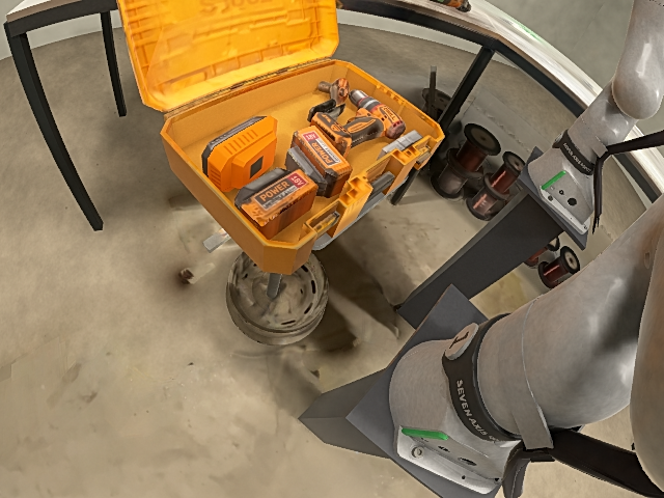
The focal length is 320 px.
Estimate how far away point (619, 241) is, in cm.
16.2
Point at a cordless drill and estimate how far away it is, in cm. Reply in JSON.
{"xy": [366, 128], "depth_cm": 62.6}
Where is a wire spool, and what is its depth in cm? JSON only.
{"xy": [444, 180], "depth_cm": 182.2}
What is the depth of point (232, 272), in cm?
115.3
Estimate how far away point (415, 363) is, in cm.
33.1
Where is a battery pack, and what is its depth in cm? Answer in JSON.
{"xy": [286, 204], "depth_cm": 45.2}
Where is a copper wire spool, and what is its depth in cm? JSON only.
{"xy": [550, 275], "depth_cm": 170.7}
